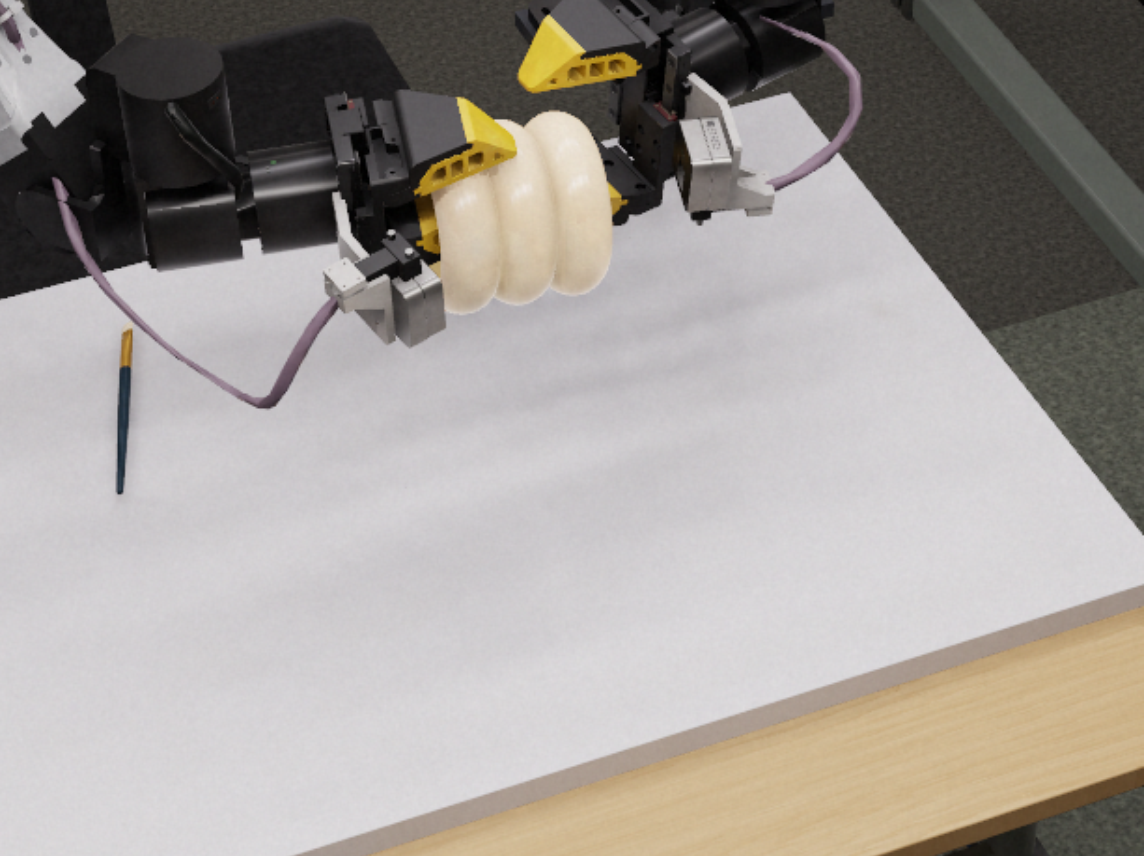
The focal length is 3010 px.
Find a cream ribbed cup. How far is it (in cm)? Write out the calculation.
Location: (557, 193)
Endpoints: (436, 224), (609, 194)
Size in the image = √((609 − 436)² + (224 − 194)²) = 176 px
Real size ≈ 9.7 cm
Depth = focal length × real size / size in the image = 3010 × 9.7 / 176 = 165.9 cm
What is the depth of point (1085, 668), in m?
1.680
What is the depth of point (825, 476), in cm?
177.9
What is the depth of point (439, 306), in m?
1.586
